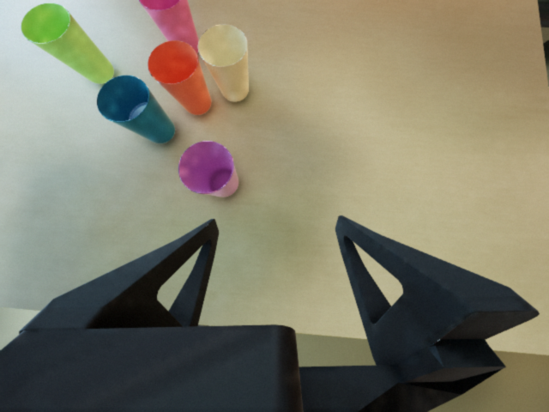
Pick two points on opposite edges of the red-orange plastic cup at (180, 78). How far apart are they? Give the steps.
Real size ~ 6.9 cm
Edge pixels: (168, 92), (198, 61)
Size in pixels = sqrt((198 - 168)**2 + (92 - 61)**2) = 43 px
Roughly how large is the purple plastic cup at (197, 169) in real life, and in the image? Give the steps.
Real size ~ 8.0 cm
Edge pixels: (178, 169), (234, 169)
Size in pixels = 234 - 178 = 56 px
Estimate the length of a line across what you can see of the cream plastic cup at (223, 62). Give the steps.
Real size ~ 6.6 cm
Edge pixels: (205, 63), (247, 62)
Size in pixels = sqrt((247 - 205)**2 + (63 - 62)**2) = 42 px
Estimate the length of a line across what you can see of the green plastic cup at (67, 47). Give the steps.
Real size ~ 6.8 cm
Edge pixels: (59, 60), (81, 27)
Size in pixels = sqrt((81 - 59)**2 + (60 - 27)**2) = 40 px
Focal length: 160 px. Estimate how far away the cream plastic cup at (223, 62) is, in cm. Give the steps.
Distance from the camera = focal length * real size / size in pixels = 160 * 6.6 / 42 = 25.1 cm
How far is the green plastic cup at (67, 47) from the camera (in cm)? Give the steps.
Distance from the camera = focal length * real size / size in pixels = 160 * 6.8 / 40 = 27.2 cm
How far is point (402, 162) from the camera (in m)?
0.312
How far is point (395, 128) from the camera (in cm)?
32.2
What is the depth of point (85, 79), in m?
0.335
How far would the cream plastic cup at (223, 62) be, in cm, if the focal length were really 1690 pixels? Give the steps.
Distance from the camera = focal length * real size / size in pixels = 1690 * 6.6 / 42 = 265.6 cm
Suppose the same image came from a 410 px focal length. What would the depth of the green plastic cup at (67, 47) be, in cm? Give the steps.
Distance from the camera = focal length * real size / size in pixels = 410 * 6.8 / 40 = 69.7 cm
